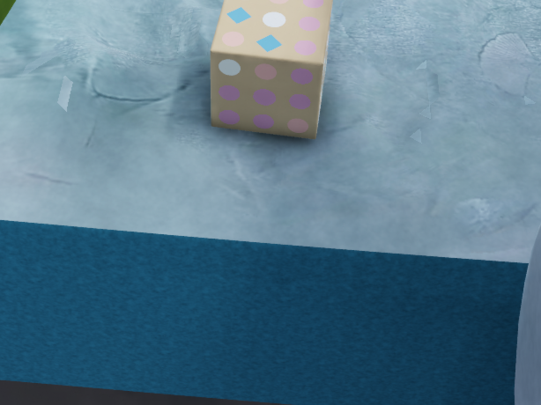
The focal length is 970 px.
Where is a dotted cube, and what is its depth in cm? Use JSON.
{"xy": [277, 29], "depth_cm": 49.1}
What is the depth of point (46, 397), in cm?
119.0
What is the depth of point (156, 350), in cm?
54.2
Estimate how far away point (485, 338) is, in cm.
51.4
